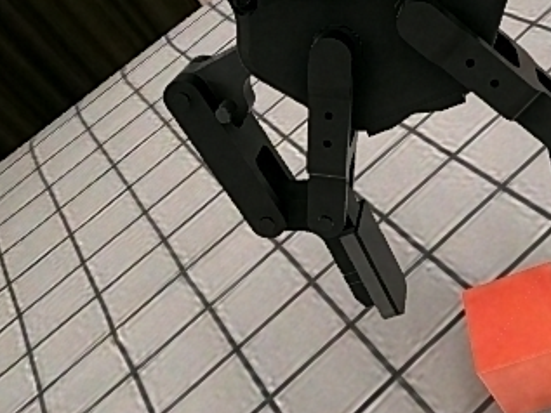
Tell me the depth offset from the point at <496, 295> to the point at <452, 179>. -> ~4.0 in.
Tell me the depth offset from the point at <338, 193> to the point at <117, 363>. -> ~6.8 in.
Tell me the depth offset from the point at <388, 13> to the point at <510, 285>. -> ~2.3 in.
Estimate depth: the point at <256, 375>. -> ~13.8 in.
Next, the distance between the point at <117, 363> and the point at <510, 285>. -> ~8.8 in.
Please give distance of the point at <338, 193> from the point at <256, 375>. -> ~5.6 in.
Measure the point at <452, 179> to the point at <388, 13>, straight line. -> ~6.8 in.
